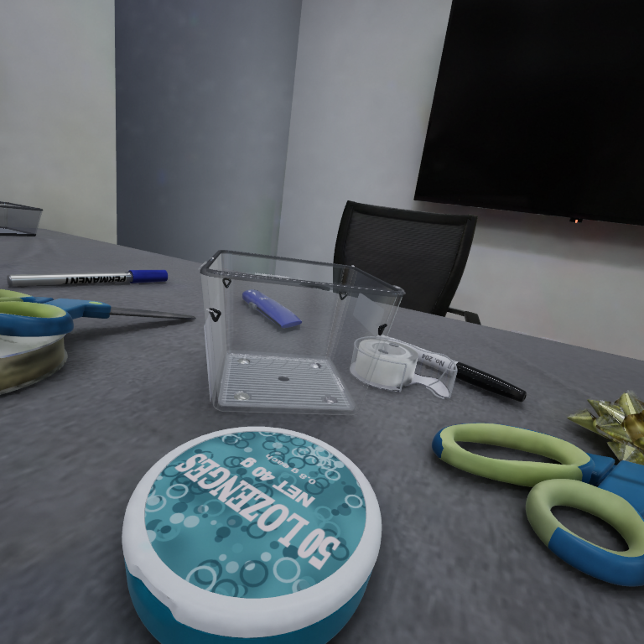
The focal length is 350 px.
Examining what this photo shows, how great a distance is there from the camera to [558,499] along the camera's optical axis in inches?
5.89

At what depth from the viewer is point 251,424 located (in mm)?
184

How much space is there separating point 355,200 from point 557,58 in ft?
2.920

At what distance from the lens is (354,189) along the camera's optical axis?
1744 millimetres

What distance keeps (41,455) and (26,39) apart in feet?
3.416

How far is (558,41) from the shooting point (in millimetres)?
1220

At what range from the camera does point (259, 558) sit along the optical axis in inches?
3.57

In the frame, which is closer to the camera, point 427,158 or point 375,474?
point 375,474

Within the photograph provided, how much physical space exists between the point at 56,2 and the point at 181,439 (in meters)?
1.122

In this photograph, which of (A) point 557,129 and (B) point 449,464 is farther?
(A) point 557,129

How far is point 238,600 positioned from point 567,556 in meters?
0.116

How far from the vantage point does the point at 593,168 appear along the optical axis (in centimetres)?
125.7

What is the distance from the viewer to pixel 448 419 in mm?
220

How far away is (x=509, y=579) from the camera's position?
0.391 feet

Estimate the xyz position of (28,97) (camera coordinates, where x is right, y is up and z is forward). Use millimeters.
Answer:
(-650, 496, 784)

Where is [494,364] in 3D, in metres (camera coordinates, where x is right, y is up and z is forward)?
(0.167, -0.041, 0.343)

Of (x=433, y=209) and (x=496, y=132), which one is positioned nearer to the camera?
(x=496, y=132)
